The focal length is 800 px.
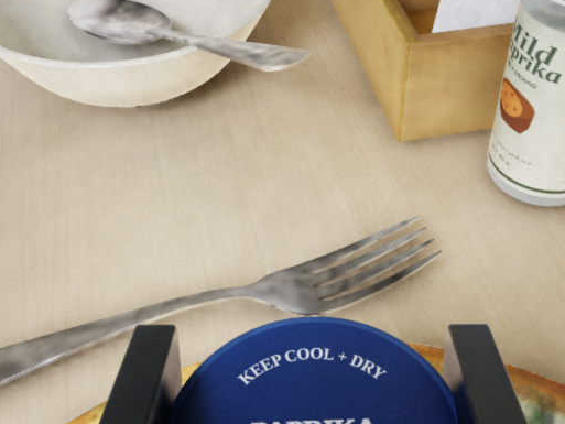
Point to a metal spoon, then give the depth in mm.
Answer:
[138, 21], 401 mm

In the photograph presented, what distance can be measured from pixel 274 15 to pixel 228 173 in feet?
0.426

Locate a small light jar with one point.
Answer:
[538, 132]

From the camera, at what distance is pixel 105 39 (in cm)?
37.5

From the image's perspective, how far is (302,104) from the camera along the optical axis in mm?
381

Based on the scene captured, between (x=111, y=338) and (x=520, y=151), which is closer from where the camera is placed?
(x=111, y=338)

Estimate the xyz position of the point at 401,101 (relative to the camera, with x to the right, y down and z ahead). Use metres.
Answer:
(0.051, -0.048, 0.342)

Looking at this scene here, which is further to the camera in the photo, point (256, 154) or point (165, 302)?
point (256, 154)

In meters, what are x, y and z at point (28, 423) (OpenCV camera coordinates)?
(-0.083, 0.069, 0.264)

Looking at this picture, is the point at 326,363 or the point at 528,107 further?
the point at 528,107

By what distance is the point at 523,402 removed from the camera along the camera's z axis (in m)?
0.243

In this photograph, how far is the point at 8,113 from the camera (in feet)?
1.252

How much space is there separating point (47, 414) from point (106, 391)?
0.065 ft

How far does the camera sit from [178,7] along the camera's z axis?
0.419 m

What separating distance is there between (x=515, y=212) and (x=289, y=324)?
8.15 inches

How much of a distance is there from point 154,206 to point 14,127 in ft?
0.294

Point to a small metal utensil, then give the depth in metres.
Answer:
(299,290), 0.296 metres

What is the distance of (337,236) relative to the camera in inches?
12.56

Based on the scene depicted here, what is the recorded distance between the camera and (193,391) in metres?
0.135

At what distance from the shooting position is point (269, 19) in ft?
1.430
